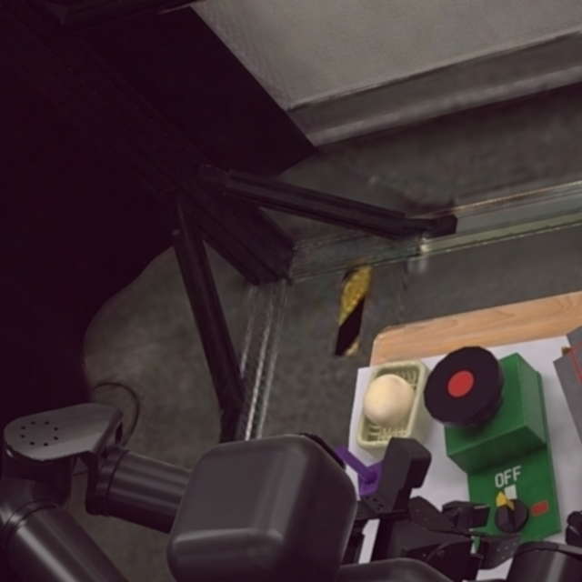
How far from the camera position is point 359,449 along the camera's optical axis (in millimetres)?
2832

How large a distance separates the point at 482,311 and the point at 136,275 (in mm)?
1465

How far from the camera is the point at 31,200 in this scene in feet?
13.222

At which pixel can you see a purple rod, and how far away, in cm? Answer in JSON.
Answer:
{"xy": [342, 452], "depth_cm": 270.5}

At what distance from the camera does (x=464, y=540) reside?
2378 millimetres

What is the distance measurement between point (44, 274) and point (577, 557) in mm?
2289

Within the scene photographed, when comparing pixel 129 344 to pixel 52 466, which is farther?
pixel 129 344

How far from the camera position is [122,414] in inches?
96.27

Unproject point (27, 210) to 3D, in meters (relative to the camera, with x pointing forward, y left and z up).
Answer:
(4.048, 0.485, 0.148)

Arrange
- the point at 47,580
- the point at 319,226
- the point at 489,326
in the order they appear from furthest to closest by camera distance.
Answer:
the point at 319,226 > the point at 489,326 > the point at 47,580

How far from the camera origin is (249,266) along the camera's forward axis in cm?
394.4

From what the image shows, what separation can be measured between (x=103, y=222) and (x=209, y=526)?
85.86 inches

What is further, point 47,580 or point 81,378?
point 81,378

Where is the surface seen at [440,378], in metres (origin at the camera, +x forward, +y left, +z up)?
(2.660, -0.181, -0.106)

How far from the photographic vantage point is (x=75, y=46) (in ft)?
11.725

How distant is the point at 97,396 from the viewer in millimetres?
4120

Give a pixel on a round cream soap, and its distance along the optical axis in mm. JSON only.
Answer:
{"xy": [393, 392], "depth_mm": 2769}

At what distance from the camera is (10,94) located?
3863 millimetres

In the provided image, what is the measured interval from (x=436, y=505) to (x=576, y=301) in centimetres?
31.9
